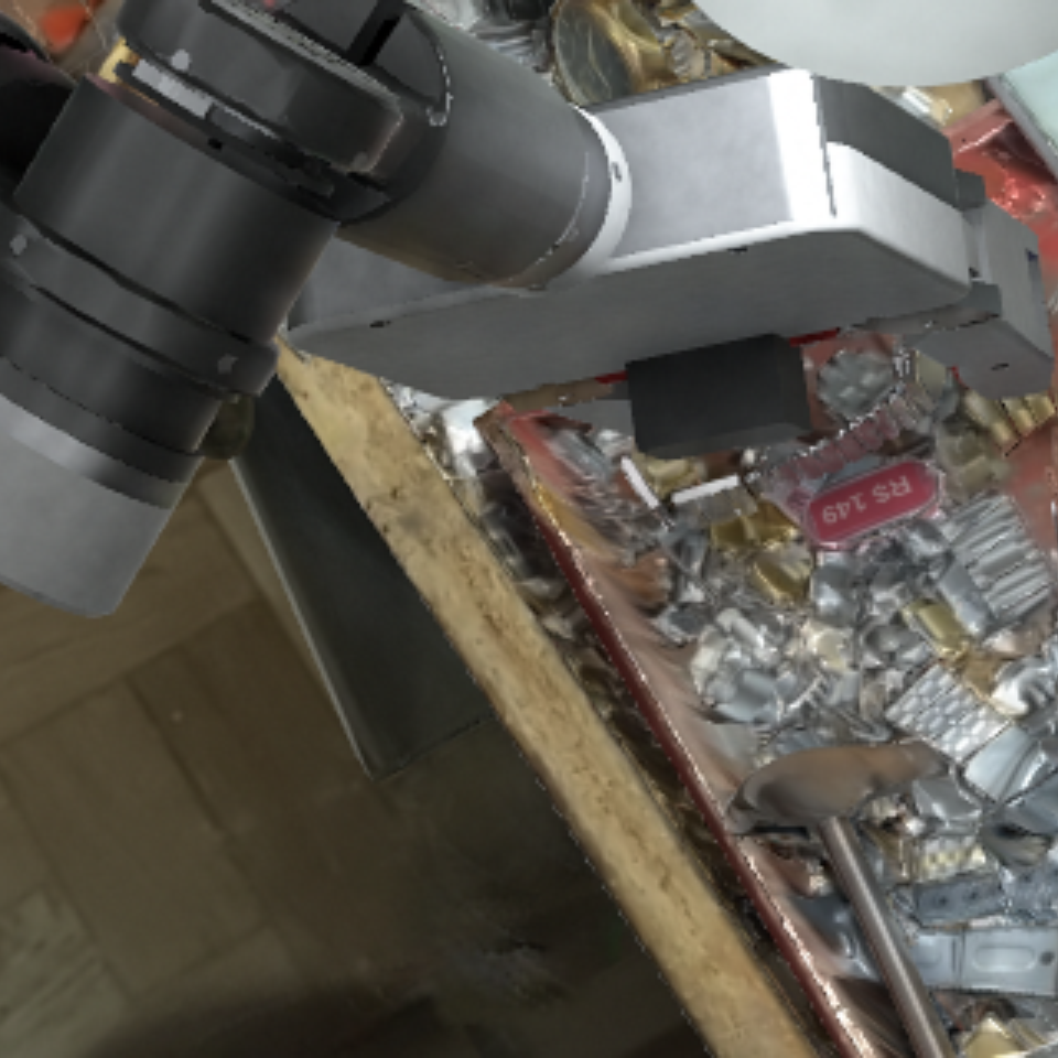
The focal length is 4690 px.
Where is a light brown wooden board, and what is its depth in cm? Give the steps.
Location: (709, 943)
Edges: (502, 724), (575, 678)
Span in pixels = sqrt((575 - 502)^2 + (724 - 678)^2) = 86 px
True span: about 2.5 cm
Depth = focal length * true span / span in pixels = 4690 * 2.5 / 86 = 136.3 cm
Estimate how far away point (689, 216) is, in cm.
107.6
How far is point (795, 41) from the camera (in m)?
0.932
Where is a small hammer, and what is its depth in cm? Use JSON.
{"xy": [795, 791], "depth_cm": 130.0}
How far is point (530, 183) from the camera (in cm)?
101.8
